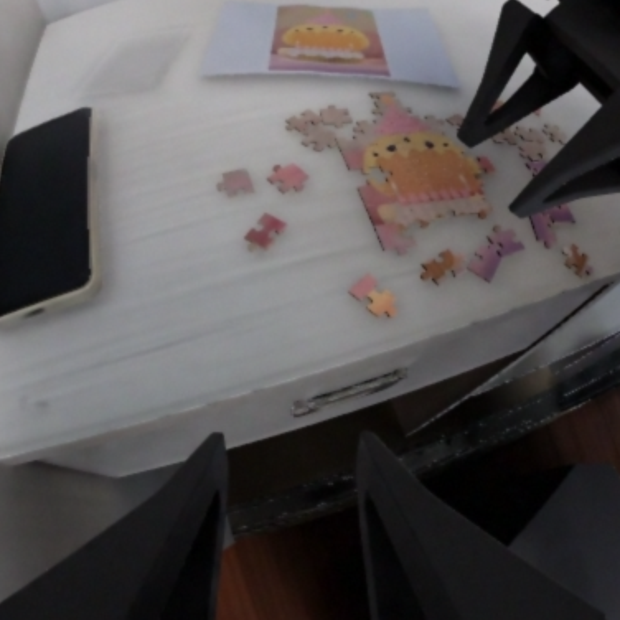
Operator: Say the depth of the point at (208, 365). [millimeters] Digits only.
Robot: 195
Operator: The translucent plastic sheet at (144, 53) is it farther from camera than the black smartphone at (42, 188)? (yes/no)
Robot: Yes.
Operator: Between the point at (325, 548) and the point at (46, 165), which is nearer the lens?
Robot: point at (46, 165)
